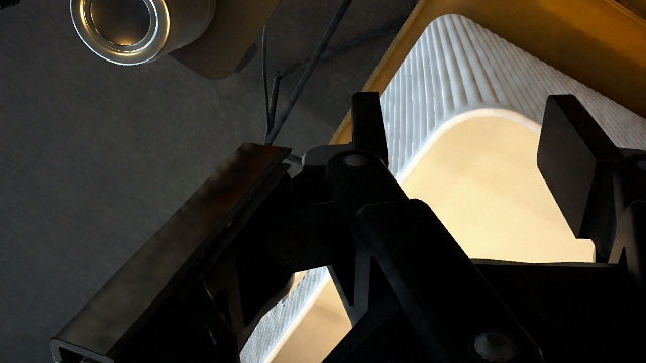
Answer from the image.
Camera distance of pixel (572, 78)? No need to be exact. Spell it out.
forty-one centimetres
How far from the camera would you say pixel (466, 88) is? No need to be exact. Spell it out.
twenty-eight centimetres
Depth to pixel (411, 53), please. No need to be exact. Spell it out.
thirty-nine centimetres
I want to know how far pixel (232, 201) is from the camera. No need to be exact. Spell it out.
eleven centimetres
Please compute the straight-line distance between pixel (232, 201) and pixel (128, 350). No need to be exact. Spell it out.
three centimetres
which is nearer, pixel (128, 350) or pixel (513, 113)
pixel (128, 350)
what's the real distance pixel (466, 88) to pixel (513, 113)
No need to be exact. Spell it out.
three centimetres
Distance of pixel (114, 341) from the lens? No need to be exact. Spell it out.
eight centimetres
